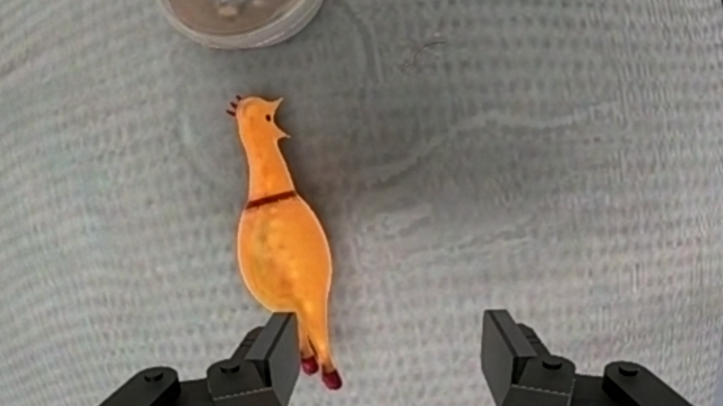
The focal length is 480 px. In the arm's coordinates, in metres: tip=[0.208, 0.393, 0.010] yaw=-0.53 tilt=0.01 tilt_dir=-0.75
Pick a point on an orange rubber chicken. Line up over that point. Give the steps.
Orange rubber chicken: at (279, 239)
Going straight down, the gripper lands at: (386, 257)
Gap right in the picture ≈ -0.047 m
Gap up in the picture ≈ 0.020 m
Picture right, in the arm's axes = (cos(yaw), sin(yaw)) = (cos(-0.53), sin(-0.53)) = (0.863, -0.506)
Picture up, in the arm's axes = (-sin(yaw), cos(yaw)) = (0.506, 0.863)
Move = gap right · picture right + gap up · picture up = -0.047 · (0.863, -0.506) + 0.020 · (0.506, 0.863) = (-0.030, 0.041) m
New position = tip + move = (0.208, 0.393) + (-0.030, 0.041) = (0.178, 0.434) m
Length of the move = √((-0.030)² + 0.041²) = 0.051 m
Already lined up (within 0.02 m)? 0.051 ≥ 0.02, so no
